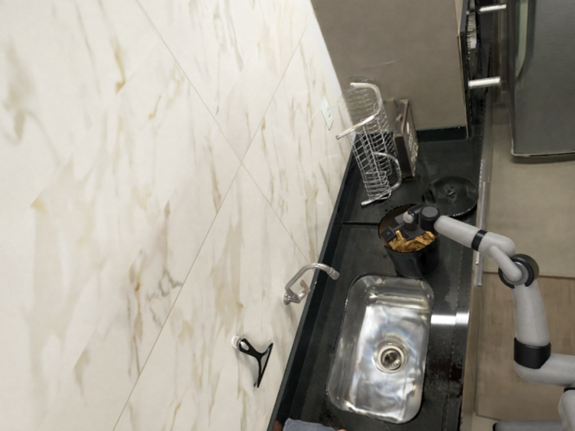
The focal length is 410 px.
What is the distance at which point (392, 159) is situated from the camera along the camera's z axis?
1.989m

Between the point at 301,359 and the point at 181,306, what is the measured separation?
70.1 cm

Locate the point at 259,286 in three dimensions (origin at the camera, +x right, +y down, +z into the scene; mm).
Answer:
(-89, 226, 1316)

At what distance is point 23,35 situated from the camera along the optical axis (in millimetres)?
668

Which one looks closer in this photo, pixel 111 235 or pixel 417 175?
pixel 111 235

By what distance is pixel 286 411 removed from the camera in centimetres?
145.2

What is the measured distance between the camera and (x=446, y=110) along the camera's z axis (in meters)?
1.813

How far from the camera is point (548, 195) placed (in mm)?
2558

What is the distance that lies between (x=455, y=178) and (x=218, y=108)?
114.3 cm

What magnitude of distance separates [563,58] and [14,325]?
2607 millimetres

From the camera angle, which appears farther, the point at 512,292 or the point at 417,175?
the point at 417,175

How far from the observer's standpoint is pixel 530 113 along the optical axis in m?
2.476

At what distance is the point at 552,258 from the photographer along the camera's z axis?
2320mm

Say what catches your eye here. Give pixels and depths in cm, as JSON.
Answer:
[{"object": "black lid", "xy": [445, 193], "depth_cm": 175.0}, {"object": "wire dish rack", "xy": [354, 128], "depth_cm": 158.7}, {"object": "chrome tap", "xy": [288, 294], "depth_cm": 141.9}, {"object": "dark brown box", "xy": [402, 124], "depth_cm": 172.1}]

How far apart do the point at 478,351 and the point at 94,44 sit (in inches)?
87.34

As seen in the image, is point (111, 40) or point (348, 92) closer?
point (111, 40)

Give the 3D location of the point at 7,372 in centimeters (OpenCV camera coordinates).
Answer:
(-44.6, 25.1, 65.8)

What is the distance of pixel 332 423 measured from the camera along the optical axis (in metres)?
1.403
